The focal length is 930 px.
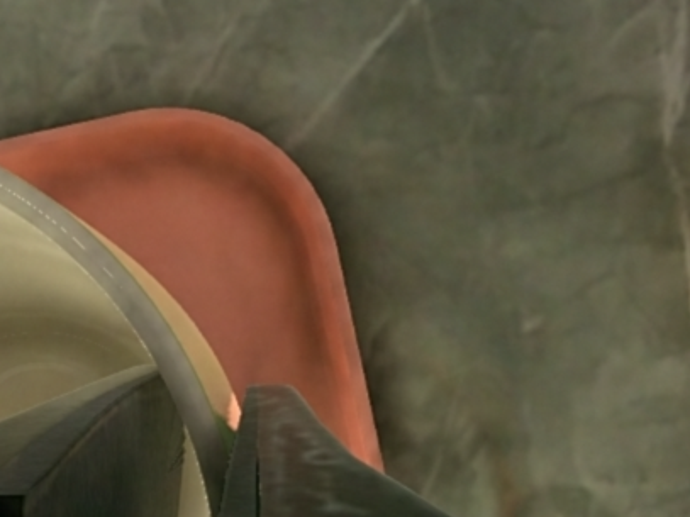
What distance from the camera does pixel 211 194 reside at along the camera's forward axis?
0.198 meters

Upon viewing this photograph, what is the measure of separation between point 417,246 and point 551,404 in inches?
1.76

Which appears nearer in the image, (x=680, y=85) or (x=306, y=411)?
(x=306, y=411)

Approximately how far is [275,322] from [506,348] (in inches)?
1.97

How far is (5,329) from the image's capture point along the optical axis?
165 mm

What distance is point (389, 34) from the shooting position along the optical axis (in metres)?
0.203

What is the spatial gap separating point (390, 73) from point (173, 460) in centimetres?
12.7

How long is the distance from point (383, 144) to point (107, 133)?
0.058 metres

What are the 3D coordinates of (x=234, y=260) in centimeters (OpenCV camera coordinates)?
(-2.4, 0.0, 19.8)

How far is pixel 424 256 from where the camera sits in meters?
0.202

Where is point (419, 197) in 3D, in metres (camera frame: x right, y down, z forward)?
(0.016, -0.013, 0.202)

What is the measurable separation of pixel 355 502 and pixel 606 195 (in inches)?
6.53

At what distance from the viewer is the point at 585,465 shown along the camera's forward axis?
0.201 m

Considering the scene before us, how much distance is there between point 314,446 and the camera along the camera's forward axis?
63mm

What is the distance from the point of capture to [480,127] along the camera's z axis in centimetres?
20.3

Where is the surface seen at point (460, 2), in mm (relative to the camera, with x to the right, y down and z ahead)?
(25, -55, 204)

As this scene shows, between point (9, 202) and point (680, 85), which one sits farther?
point (680, 85)

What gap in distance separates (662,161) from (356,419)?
0.086 meters

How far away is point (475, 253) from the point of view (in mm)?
202

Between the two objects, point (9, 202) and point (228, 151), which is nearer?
point (9, 202)

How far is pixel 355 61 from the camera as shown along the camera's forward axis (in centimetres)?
20.3
